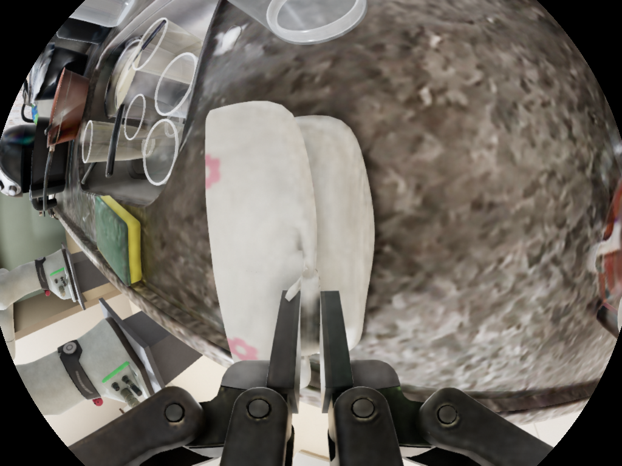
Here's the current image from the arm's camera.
Q1. i need the depth for the green sponge near (112, 241)
A) 291 mm
B) 183 mm
C) 115 mm
D) 72 mm
A1. B)

Q2. From the camera, how far is the point at (358, 336)?
A) 197 mm
B) 45 mm
C) 120 mm
D) 73 mm
A2. C)

Q3. Say the depth of the point at (229, 167).
A) 158 mm
B) 85 mm
C) 45 mm
A3. B)

Q4. Please report the distance between the lens and the point at (265, 246).
A) 86 mm
B) 134 mm
A4. A)

Q5. Which sits in front relative to the camera, the point at (119, 95) or the point at (292, 384)?
A) the point at (119, 95)
B) the point at (292, 384)
A5. B)

Q6. Camera-wise, the point at (312, 406) or the point at (134, 166), which is closer?
A) the point at (134, 166)
B) the point at (312, 406)
A6. A)

Q7. So how far is the green sponge near (112, 241) from the point at (292, 384)?
A) 542 mm
B) 262 mm
A7. B)

Q8. How far is the point at (312, 406) located from the point at (358, 336)?
A) 6481 mm
B) 2607 mm
C) 4110 mm
D) 1653 mm
A8. D)

